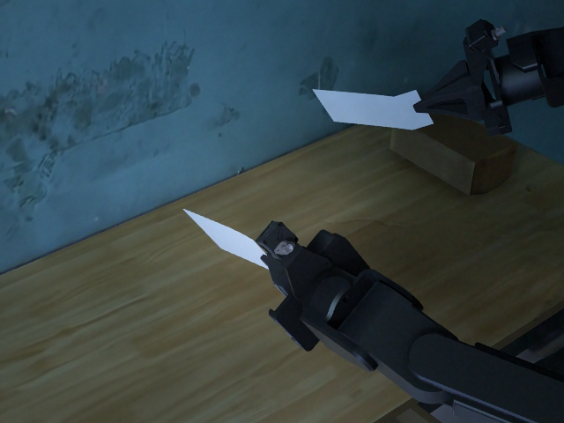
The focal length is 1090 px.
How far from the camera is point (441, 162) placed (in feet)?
4.761

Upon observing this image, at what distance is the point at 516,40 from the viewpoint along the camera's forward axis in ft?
4.050

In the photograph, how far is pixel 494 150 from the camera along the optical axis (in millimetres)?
1434

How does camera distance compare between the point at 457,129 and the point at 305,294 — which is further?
the point at 457,129

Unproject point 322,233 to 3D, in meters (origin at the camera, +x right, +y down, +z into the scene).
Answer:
(0.039, 0.021, 1.043)

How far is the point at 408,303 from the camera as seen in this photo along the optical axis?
95.4 cm

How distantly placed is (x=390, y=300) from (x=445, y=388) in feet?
0.299

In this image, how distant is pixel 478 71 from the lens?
1.231 meters

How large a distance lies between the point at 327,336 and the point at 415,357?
8.8 cm

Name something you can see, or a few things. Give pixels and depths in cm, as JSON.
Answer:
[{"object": "white paper", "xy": [228, 238], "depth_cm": 116.0}]

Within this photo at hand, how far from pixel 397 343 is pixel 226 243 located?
30.5 cm

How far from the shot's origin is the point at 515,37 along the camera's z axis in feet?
4.057

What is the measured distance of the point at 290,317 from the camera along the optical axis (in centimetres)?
102.2

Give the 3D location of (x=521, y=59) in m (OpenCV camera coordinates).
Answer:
(0.265, -0.168, 1.212)

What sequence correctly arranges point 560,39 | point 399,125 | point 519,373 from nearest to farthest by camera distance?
point 519,373 → point 560,39 → point 399,125

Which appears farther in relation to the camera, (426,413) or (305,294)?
(426,413)

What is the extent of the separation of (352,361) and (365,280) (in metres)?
0.074

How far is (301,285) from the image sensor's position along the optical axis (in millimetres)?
1014
